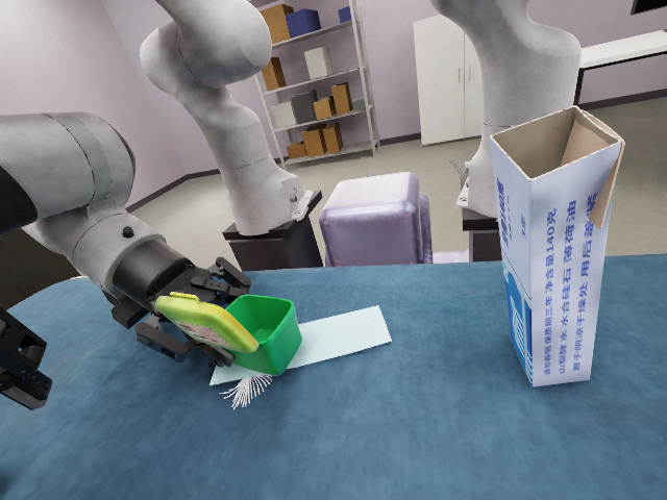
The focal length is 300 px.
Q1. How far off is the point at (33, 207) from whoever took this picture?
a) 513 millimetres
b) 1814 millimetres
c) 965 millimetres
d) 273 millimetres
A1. d)

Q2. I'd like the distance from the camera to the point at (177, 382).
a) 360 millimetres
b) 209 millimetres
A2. a)

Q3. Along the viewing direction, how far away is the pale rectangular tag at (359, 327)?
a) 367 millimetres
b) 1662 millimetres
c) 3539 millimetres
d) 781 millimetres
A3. a)

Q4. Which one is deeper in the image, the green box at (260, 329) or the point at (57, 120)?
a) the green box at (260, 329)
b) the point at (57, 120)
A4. a)

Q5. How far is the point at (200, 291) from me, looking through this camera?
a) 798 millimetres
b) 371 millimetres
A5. b)

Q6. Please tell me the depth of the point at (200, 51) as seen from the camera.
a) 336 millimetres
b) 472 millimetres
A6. b)

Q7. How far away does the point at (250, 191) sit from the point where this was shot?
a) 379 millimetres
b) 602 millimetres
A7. b)

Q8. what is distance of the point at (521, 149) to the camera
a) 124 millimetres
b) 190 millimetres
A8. b)

